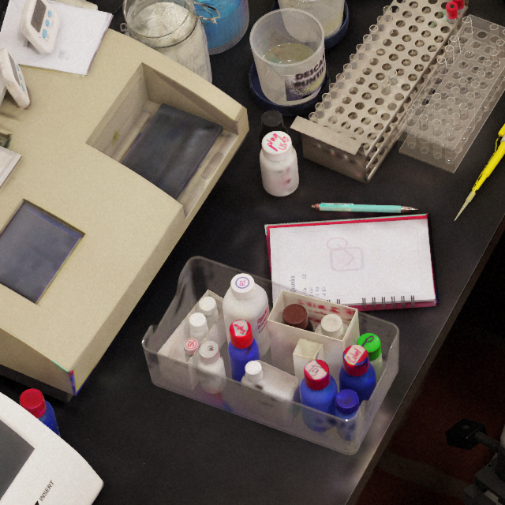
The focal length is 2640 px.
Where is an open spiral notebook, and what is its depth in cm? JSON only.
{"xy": [340, 266], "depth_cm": 337.0}
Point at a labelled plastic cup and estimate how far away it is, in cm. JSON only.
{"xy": [283, 47], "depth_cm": 355.6}
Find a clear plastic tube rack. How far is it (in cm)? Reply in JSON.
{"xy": [440, 151], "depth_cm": 344.5}
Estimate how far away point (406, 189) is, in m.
3.46
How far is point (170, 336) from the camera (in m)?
3.26
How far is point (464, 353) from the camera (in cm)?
439.3
